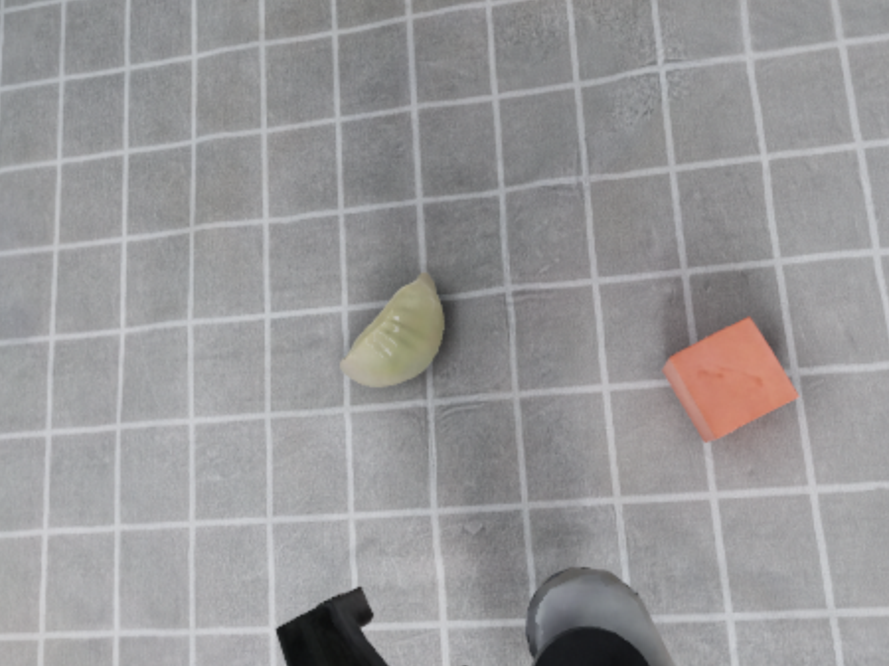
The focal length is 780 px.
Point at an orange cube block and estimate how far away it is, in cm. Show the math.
Position in the image: (733, 390)
Edge pixels: (681, 403), (776, 355)
Apparent span = √((776 − 681)² + (403 − 355)²) = 106 px
Real span ≈ 4.3 cm
Depth = focal length × real span / apparent span = 780 × 4.3 / 106 = 31.6 cm
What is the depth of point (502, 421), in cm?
34.2
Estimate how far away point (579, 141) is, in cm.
35.7
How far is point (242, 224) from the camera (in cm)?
38.4
